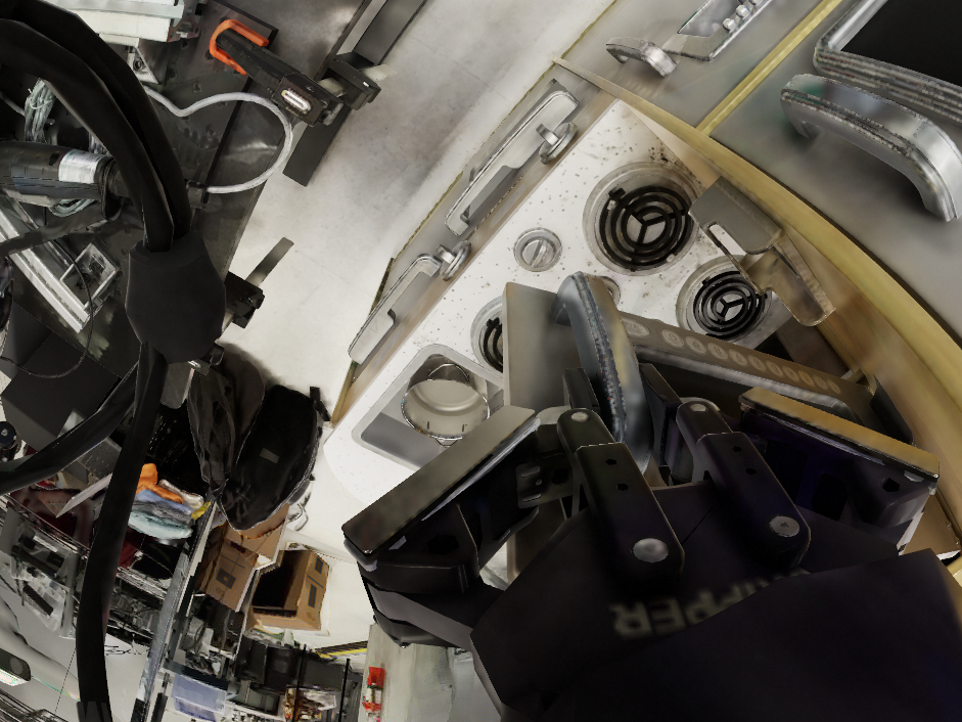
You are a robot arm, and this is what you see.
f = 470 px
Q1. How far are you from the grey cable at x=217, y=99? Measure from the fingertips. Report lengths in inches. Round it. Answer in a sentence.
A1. The distance from the fingertips to the grey cable at x=217, y=99 is 11 in.

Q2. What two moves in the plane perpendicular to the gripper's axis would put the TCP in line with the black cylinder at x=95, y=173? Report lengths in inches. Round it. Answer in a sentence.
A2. To center the black cylinder at x=95, y=173 on the tool axis, the gripper moves 13 in left and 4 in up.

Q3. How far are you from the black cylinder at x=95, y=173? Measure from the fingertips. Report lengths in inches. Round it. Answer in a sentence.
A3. The distance from the fingertips to the black cylinder at x=95, y=173 is 15 in.

